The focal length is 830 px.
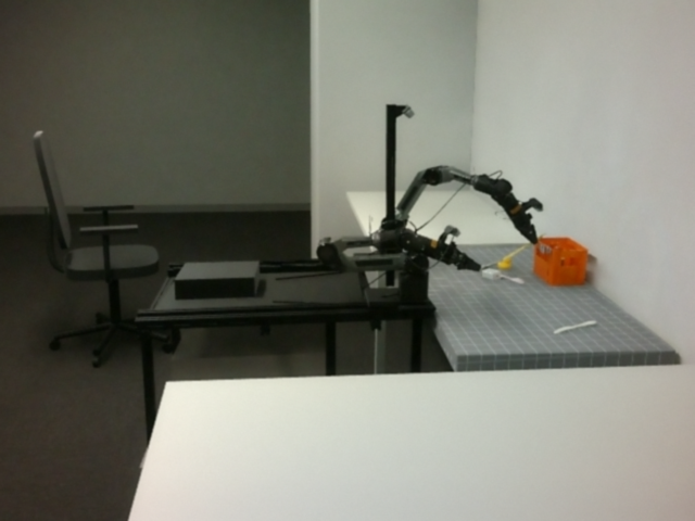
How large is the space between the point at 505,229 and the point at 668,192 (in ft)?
4.401

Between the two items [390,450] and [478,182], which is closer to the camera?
[390,450]

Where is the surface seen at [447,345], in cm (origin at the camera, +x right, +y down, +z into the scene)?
(28.9, 24.6, 237.8)

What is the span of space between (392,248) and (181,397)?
882mm

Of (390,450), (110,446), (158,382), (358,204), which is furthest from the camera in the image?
(358,204)

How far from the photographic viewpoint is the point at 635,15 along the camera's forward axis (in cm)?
255.2

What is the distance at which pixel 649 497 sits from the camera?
1.507 metres

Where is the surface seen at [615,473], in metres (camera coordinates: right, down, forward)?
(0.516, 0.411, 1.590)

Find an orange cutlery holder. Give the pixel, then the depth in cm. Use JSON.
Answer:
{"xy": [547, 258], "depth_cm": 292.6}

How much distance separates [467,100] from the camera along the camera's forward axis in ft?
14.828

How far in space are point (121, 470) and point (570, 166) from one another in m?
2.036

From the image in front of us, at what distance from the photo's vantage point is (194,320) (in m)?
2.445

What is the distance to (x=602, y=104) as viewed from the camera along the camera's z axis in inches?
110.91

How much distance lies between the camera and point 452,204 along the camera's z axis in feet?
13.937

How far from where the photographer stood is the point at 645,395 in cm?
194.3

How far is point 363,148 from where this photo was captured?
452.9cm

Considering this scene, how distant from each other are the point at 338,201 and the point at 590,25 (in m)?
1.977

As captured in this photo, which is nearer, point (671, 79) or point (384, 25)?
point (671, 79)
